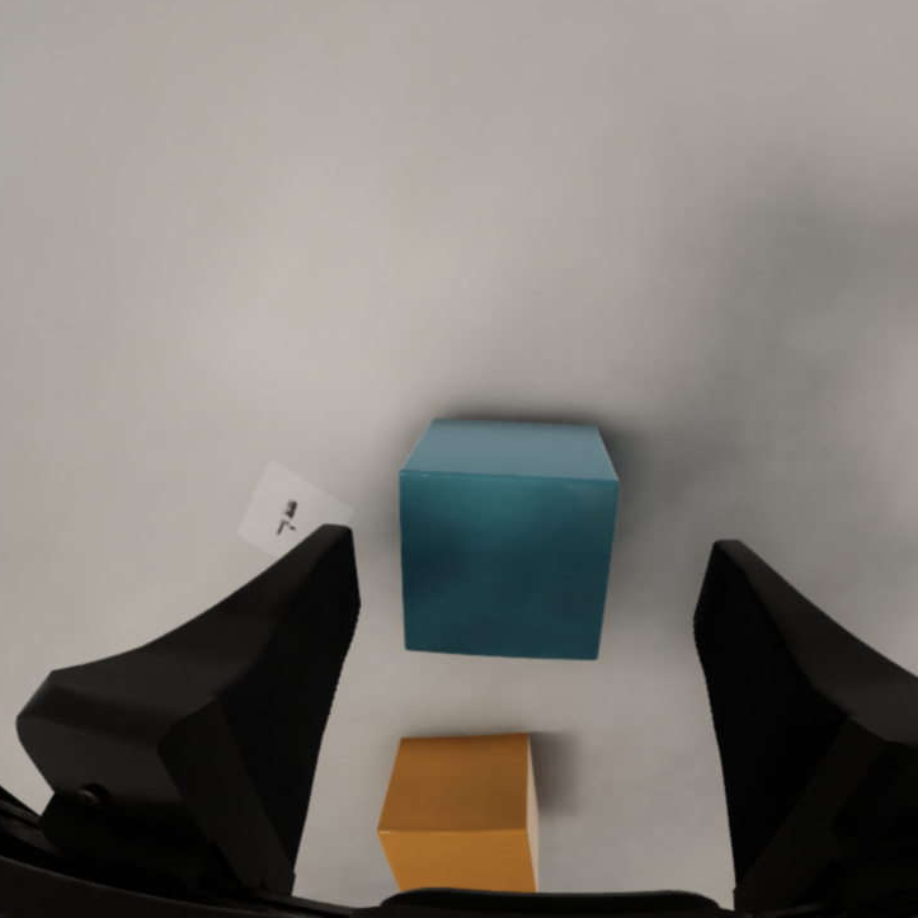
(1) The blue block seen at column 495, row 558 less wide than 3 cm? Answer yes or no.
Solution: no
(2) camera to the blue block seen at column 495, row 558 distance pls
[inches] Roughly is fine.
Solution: 5 in.
